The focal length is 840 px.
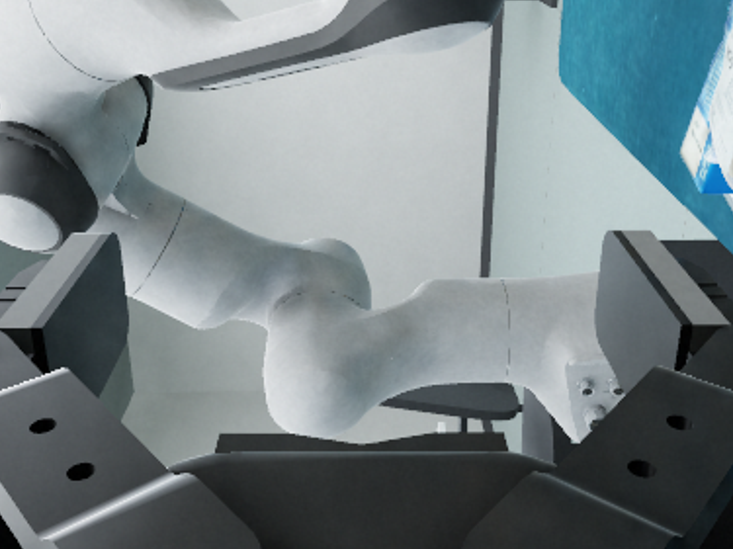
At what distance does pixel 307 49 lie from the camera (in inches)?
19.43

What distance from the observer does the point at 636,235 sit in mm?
140

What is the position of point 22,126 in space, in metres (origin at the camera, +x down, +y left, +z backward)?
(-0.116, 0.267, -0.642)

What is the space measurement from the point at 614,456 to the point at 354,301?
79.7 centimetres

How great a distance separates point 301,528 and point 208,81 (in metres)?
0.50

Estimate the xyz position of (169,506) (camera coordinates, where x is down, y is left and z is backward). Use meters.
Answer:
(0.018, 0.016, -0.068)

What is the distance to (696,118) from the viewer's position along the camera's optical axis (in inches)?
23.57

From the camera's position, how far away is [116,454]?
0.255ft

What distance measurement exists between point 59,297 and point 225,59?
0.43 m

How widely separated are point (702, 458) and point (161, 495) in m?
0.05

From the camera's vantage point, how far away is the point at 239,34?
51.4 centimetres

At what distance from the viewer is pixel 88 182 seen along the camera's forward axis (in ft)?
2.21

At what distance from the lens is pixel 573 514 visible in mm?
67

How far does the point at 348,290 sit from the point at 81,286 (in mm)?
755

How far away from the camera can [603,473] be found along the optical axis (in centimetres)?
7.5

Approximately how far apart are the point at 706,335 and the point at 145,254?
0.71 metres

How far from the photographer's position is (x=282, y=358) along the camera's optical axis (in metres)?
0.81

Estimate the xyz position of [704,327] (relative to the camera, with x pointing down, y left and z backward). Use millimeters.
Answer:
(7, -45, -112)
